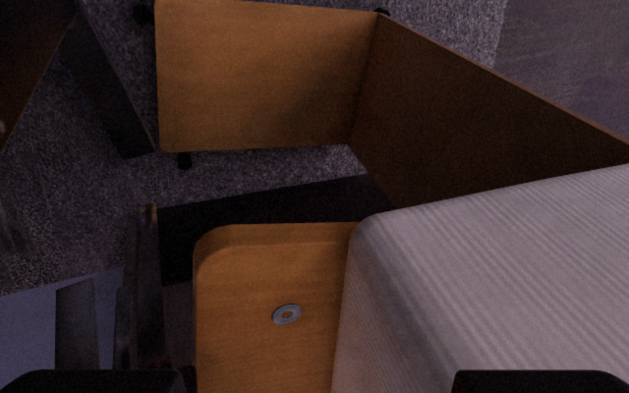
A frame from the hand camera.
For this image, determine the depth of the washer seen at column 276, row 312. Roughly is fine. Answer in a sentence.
Measured from the camera, the washer seen at column 276, row 312 is 25 cm away.
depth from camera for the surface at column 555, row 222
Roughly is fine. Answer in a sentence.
The z-distance from the camera to the surface at column 555, row 222 is 22 cm.
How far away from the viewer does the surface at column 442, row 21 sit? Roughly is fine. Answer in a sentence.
Relative to the camera, the surface at column 442, row 21 sits at a depth of 92 cm.
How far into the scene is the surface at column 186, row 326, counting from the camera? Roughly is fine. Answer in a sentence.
Along the camera's viewing axis, the surface at column 186, row 326 is 71 cm out.
